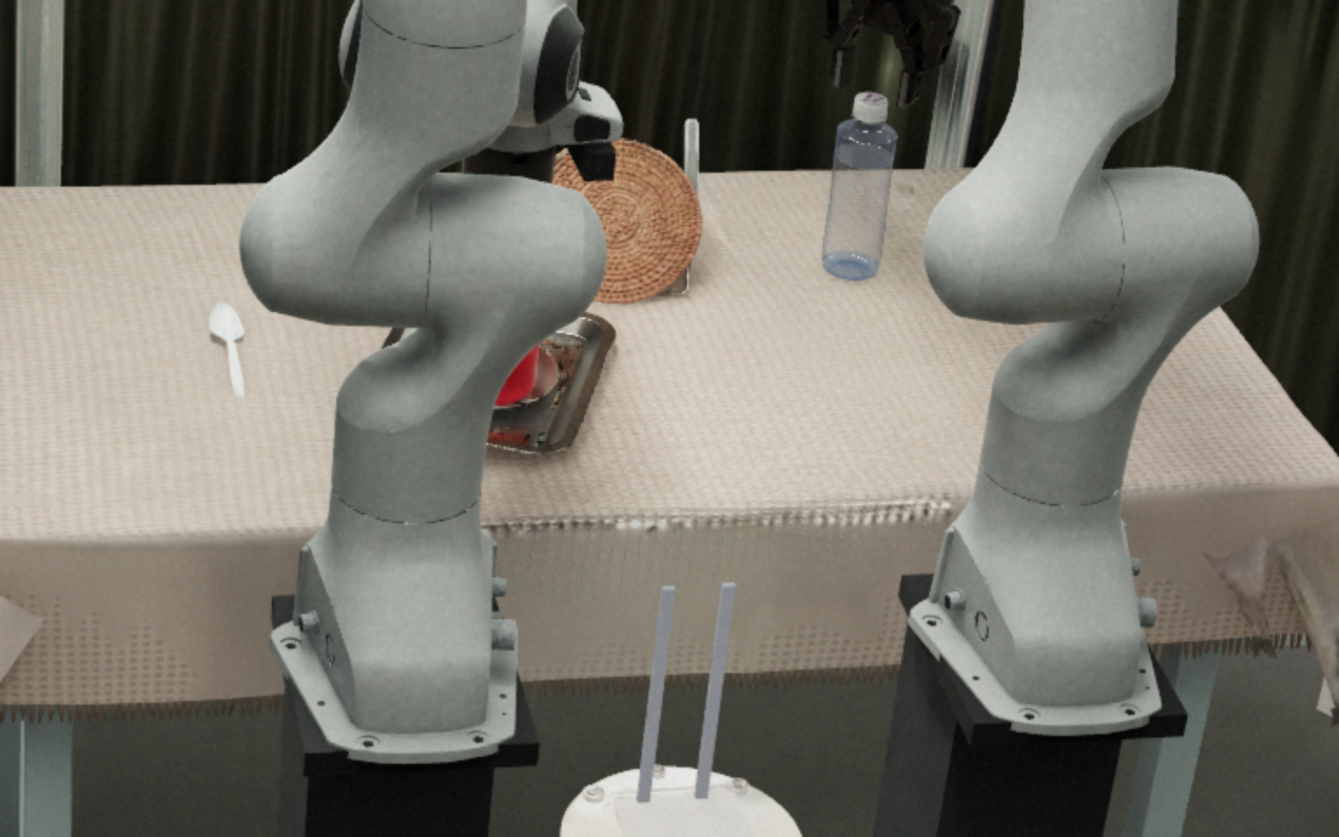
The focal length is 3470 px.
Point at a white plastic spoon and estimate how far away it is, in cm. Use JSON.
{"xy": [227, 318], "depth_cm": 302.6}
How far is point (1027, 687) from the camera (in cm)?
260.1
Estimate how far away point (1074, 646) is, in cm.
259.3
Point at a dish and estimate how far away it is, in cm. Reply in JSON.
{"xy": [551, 372], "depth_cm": 299.2}
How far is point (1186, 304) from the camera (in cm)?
254.4
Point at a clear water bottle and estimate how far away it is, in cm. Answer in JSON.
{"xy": [851, 234], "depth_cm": 319.2}
